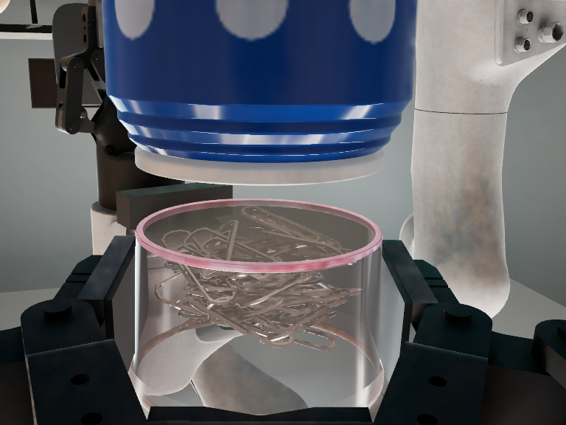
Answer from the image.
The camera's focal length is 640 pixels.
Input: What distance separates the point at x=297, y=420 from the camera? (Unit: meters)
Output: 0.088
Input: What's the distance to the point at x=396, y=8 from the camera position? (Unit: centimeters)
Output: 11.5
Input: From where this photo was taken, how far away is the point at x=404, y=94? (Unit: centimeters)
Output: 12.4
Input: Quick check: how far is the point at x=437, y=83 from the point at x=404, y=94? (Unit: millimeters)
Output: 650
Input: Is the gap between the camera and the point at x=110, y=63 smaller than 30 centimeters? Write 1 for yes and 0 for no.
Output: 1
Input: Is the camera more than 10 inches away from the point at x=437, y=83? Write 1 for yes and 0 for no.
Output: 1
